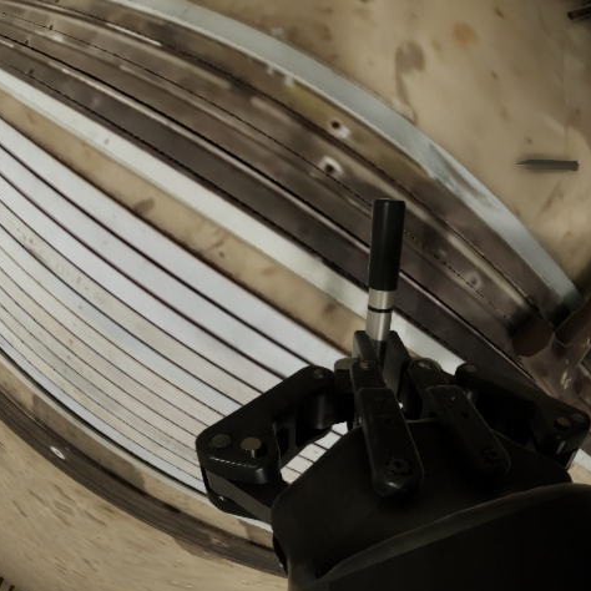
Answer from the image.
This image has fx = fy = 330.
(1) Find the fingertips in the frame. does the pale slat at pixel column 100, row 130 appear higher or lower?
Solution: higher
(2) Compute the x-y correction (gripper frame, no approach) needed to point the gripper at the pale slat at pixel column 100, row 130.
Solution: left by 0.195 meters, up by 0.141 meters
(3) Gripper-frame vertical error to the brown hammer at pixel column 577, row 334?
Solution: down by 0.016 meters
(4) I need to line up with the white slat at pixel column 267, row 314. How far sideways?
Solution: left by 0.065 meters
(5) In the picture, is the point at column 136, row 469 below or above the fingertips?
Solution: below
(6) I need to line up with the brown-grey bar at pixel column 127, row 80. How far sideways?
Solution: left by 0.169 meters
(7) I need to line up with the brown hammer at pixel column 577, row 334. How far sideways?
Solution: right by 0.187 meters
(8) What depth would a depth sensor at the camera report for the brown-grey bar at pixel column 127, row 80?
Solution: 0.180 meters
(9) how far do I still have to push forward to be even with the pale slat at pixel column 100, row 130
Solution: 0.070 meters
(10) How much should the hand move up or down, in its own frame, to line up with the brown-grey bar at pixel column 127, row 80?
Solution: up by 0.176 meters
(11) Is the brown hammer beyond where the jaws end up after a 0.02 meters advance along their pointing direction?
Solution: yep
